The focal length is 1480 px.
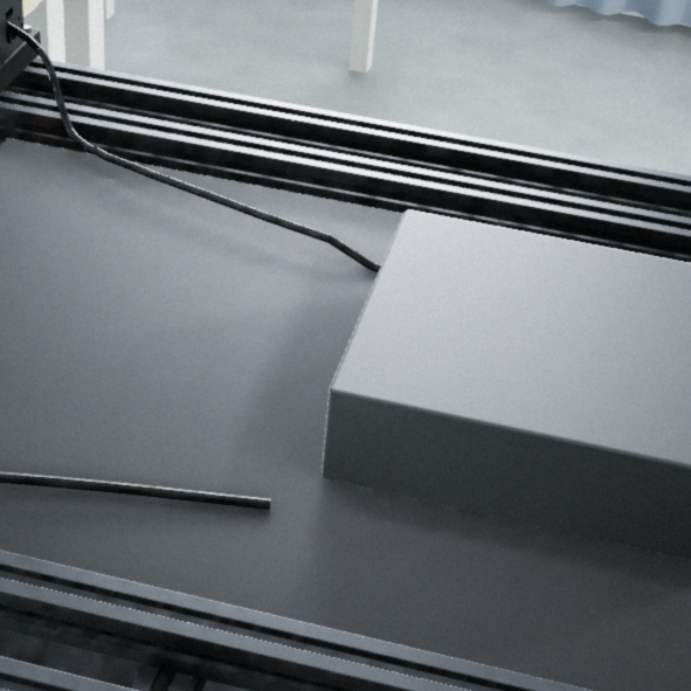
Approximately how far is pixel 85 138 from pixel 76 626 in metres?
0.56

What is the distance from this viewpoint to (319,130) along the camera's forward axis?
1262 mm

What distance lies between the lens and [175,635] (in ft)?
2.54

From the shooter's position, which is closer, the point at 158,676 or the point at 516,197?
the point at 158,676

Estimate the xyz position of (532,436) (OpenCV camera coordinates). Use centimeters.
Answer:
(10.9, 5.3, 86.4)

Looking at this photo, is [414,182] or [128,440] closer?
[128,440]

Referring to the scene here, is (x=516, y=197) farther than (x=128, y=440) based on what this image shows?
Yes

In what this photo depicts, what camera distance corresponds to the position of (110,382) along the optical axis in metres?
0.98

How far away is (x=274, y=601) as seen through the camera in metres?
0.83

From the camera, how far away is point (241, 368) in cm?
100.8

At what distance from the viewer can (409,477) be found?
903 millimetres

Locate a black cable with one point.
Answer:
(46, 59)

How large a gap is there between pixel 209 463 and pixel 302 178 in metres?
0.36

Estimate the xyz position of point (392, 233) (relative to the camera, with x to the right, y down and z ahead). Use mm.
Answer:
(37, -89, 1170)

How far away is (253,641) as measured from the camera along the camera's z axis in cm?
77.3

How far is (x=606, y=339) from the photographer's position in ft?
3.11

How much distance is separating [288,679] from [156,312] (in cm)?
35.7

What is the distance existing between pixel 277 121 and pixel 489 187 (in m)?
0.20
